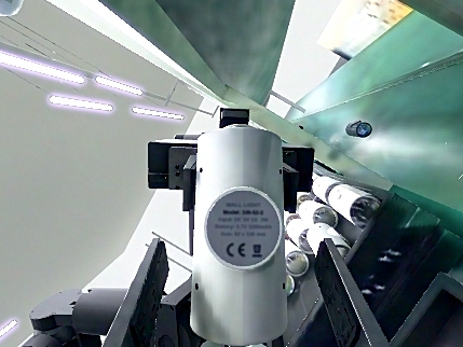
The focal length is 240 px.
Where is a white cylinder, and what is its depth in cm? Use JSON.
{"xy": [242, 304], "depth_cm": 11.0}
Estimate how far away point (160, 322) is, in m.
0.309
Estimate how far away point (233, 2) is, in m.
0.326
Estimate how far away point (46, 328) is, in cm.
42.4
